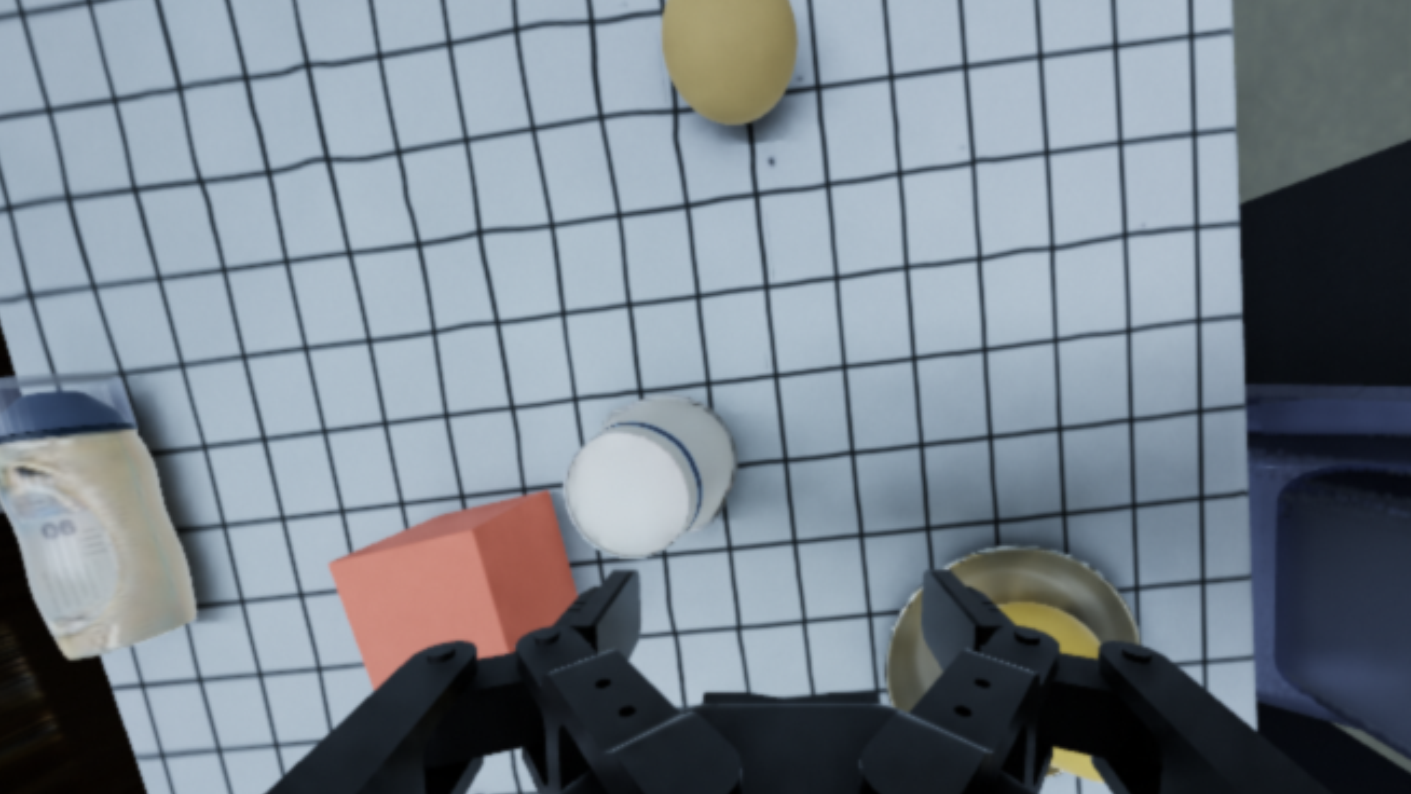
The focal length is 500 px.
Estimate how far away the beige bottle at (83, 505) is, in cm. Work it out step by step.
Actual size ≈ 11.4 cm
Edge pixels: (58, 428), (131, 647)
Size in pixels = √((131 - 58)² + (647 - 428)²) = 231 px
Depth = focal length × actual size / size in pixels = 500 × 11.4 / 231 = 24.7 cm
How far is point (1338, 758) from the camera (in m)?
0.46
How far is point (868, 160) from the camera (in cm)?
25.3
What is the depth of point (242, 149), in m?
0.26
